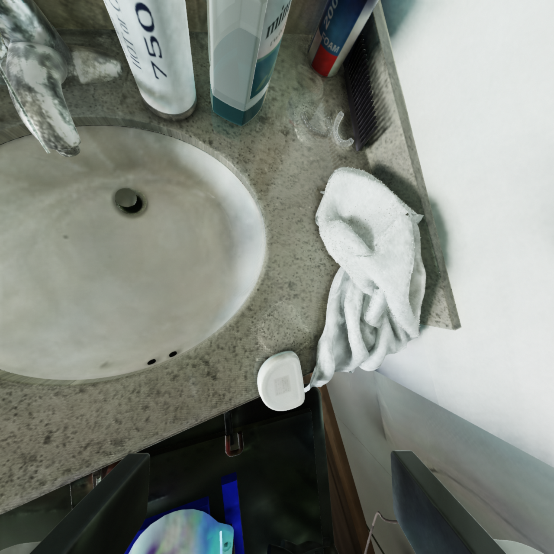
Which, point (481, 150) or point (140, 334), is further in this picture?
point (140, 334)

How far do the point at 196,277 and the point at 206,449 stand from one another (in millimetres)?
324

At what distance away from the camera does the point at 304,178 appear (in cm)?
35.9

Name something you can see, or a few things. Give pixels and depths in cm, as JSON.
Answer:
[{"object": "blue shaving foam can", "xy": [348, 13], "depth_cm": 28.9}, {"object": "chrome faucet", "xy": [44, 78], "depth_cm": 20.8}, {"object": "white bottle", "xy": [159, 75], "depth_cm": 23.8}, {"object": "light grey towel", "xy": [373, 326], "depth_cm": 38.2}, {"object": "black comb", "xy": [356, 98], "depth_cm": 36.2}, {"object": "clear mouthwash bottle", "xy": [261, 26], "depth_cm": 20.4}]

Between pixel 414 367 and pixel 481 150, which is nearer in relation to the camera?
pixel 481 150

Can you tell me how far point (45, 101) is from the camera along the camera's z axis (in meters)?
0.206

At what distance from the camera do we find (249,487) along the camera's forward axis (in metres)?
0.413

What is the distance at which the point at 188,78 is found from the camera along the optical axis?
260 millimetres

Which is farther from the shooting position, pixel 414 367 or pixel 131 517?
pixel 414 367

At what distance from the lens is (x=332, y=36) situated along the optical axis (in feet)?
1.045

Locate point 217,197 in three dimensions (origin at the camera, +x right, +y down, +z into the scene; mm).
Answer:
(-119, -160, 427)

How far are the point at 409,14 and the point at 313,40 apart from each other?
13.8 cm

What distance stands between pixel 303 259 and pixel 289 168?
0.153 metres

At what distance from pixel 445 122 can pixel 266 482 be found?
67.9cm

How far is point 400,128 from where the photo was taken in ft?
1.063

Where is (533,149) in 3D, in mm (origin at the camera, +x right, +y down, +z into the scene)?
(268, -133, 221)

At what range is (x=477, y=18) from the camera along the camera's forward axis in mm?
233

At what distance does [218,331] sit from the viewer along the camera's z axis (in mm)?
315
